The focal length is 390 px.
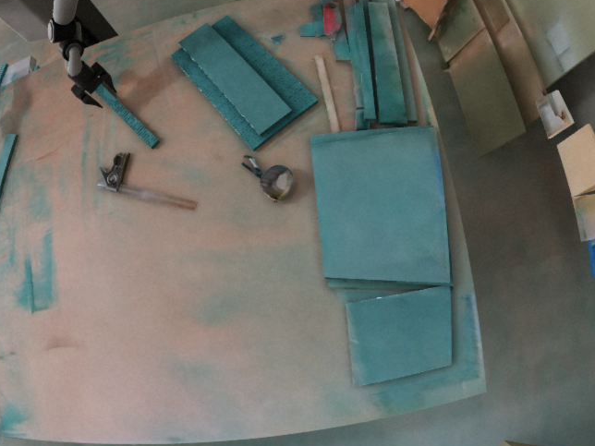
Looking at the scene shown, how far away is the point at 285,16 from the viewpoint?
1.02 m

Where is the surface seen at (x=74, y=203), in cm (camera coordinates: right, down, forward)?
(-63.3, -6.5, 97.2)

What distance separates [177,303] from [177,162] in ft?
1.19

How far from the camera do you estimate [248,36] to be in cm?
99.7

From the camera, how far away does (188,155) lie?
38.11 inches

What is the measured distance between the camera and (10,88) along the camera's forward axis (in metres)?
1.06

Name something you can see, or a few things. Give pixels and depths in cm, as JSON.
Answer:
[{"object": "teal board", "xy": [382, 234], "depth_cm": 87.0}, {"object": "wide teal grooved panel", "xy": [258, 62], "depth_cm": 98.1}, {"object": "teal grooved strip", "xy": [104, 93], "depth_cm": 100.1}]

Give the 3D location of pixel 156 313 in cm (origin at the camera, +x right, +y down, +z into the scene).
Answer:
(-35.7, 22.4, 91.0)

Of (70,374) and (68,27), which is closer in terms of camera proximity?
(68,27)

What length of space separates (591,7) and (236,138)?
1.44 meters

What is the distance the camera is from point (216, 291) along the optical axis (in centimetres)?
91.0

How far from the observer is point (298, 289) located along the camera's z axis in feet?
2.95

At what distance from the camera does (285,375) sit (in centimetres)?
86.9

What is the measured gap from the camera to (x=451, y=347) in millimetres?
838

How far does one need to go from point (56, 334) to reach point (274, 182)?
75.1 centimetres

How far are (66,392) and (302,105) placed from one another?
1.03 meters
